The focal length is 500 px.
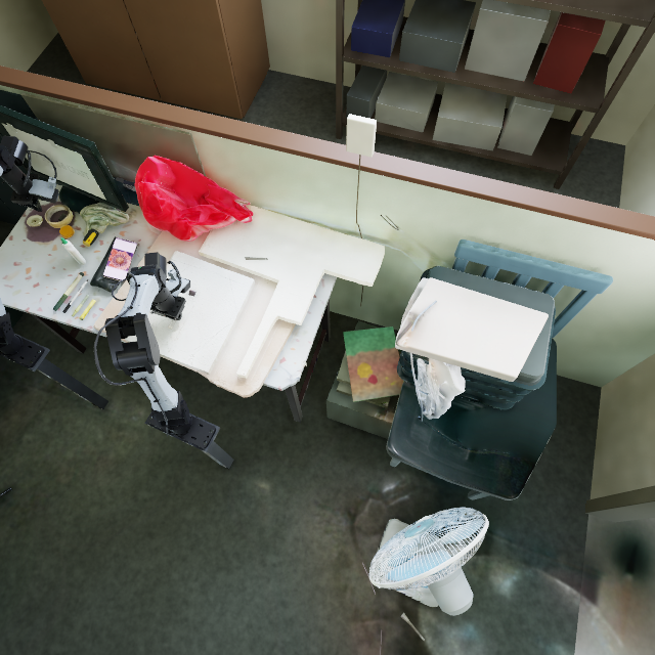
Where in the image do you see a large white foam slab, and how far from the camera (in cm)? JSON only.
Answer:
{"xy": [302, 244], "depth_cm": 167.9}

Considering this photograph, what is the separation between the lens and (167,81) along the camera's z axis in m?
2.73

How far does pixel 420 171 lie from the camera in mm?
1412

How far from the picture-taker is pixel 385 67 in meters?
2.33

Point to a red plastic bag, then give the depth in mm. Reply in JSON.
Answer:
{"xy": [195, 211], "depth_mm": 1660}

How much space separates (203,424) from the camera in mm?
1463

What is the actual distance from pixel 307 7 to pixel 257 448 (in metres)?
2.25

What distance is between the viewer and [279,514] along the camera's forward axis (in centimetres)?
198.5

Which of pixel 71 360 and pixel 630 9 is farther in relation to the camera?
pixel 71 360

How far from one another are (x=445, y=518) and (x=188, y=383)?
123.3 cm

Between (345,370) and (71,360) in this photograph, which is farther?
(71,360)

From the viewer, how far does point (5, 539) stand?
196.3 centimetres

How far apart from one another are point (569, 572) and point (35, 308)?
213.2 cm

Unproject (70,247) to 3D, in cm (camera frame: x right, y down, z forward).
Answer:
(-84.2, -26.3, 163.4)

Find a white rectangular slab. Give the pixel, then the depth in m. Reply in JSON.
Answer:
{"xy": [497, 325], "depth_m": 1.433}

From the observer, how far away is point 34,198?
1.59 m

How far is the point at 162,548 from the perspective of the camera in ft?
6.37

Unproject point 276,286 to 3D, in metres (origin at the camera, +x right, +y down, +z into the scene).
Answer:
(-0.164, -0.134, 1.614)

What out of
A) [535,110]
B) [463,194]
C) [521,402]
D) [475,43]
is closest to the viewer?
[463,194]

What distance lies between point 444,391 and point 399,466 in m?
0.71
